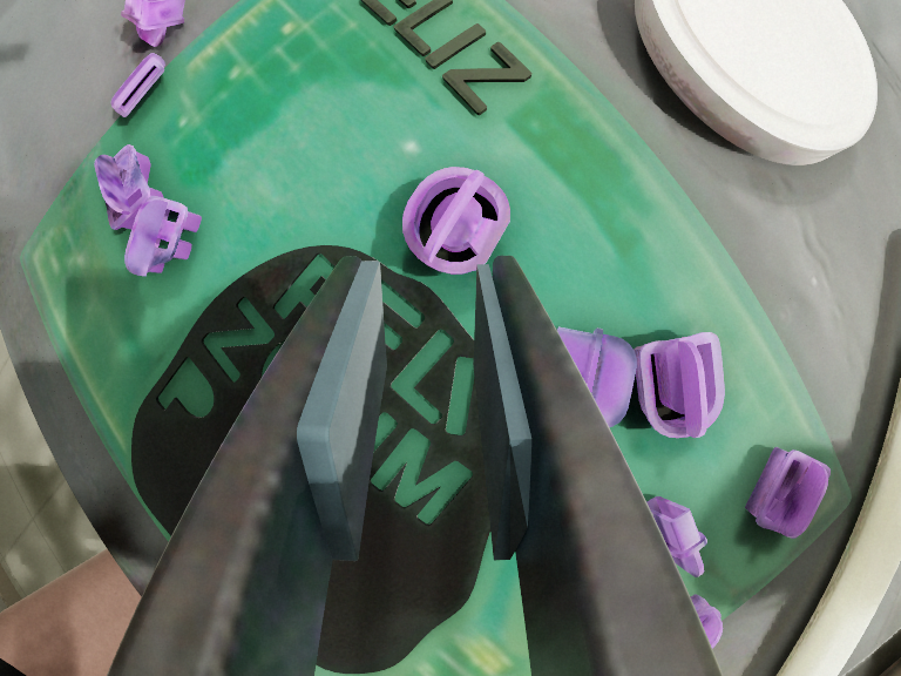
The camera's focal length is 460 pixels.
Could you work out how far sideways the hand has to go to line up with the spot at (690, 448), in centimetres?
8.0 centimeters to the right, roughly.
How far do I shift left or right to line up with the spot at (532, 218), in centimetres?
2.9 centimeters to the right, roughly.
Operator question: how far should I jog the arm left/right and up/down to center on the spot at (883, 120), in centimetres?
Roughly 18.8 centimeters to the right and 5.7 centimeters up.
How much higher or lower than the tool line is the spot at (532, 218), as seen by the wrist camera, in centimetres?
Moving 0.2 centimeters up aligns it.
Given the gripper's current pointing direction, how far ahead of the fingertips is the spot at (690, 448), in centimetres?
It's 2.0 centimeters.
